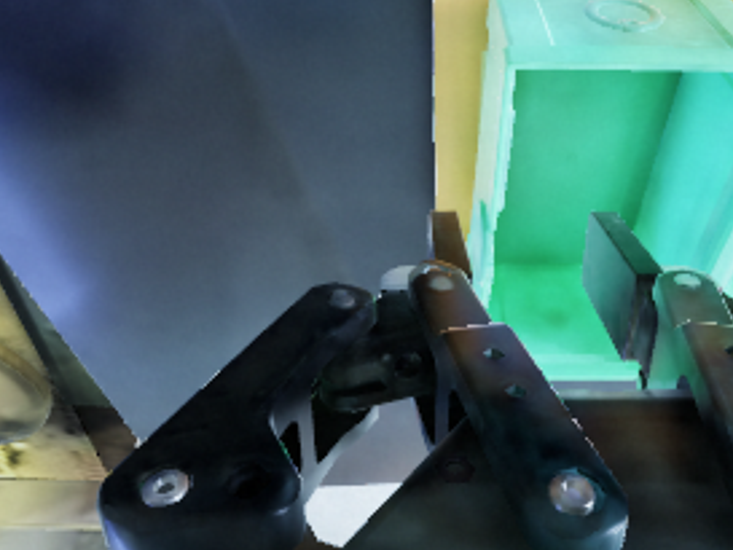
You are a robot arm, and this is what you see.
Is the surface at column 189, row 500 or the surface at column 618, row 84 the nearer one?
The surface at column 189, row 500.
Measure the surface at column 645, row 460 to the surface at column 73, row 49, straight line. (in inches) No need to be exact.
9 inches.
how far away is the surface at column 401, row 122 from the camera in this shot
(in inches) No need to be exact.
10 inches.
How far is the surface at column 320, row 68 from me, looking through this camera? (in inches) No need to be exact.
9 inches.
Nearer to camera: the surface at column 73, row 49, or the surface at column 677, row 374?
The surface at column 677, row 374.
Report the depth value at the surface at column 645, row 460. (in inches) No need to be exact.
3 inches.
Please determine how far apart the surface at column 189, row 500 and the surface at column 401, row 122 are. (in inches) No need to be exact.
8 inches.
